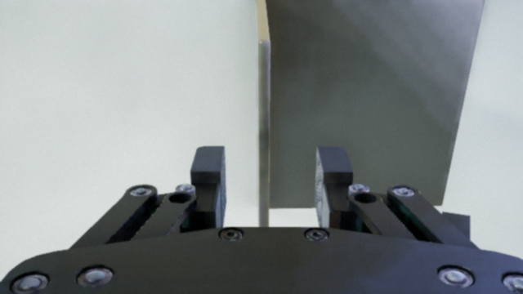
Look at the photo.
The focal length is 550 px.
Gripper-frame vertical error to pixel (94, 2)?
A: 45 mm down
B: 45 mm up
Answer: B
left/right + up/down from the gripper's centerline to pixel (353, 123)
A: 29 mm to the left, 4 mm up
B: 29 mm to the right, 4 mm up
Answer: B
how much left or right till im lined up with pixel (94, 2)
A: 53 mm to the left
B: 53 mm to the right
Answer: A
Need the left-right offset of pixel (355, 159) wrt the fingertips.
A: 31 mm to the left
B: 31 mm to the right
Answer: B
